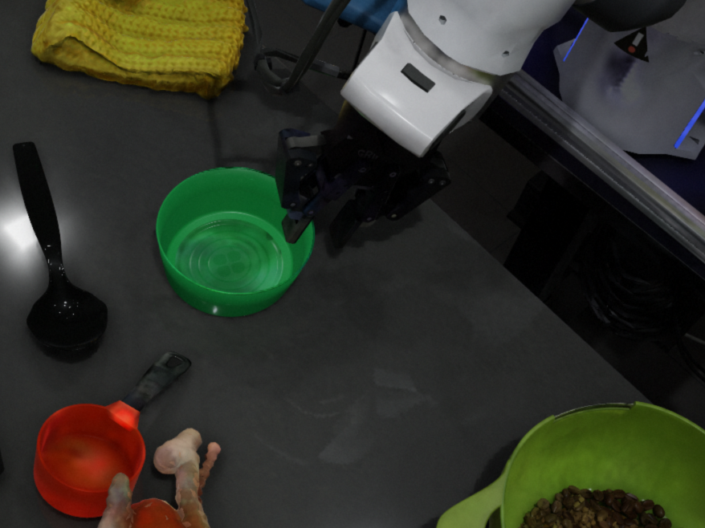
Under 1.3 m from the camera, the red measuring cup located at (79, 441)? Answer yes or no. Yes.
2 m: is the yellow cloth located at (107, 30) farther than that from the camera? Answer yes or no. No.
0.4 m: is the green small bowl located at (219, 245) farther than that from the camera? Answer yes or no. Yes.
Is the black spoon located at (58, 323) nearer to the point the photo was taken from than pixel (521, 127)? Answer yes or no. Yes.
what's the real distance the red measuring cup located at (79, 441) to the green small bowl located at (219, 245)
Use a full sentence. The vector from the red measuring cup located at (79, 441) to the green small bowl located at (219, 245) has a length of 0.198 m.
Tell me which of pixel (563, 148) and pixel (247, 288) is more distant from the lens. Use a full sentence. Depth comparison of pixel (563, 148) and pixel (247, 288): the farther is pixel (563, 148).
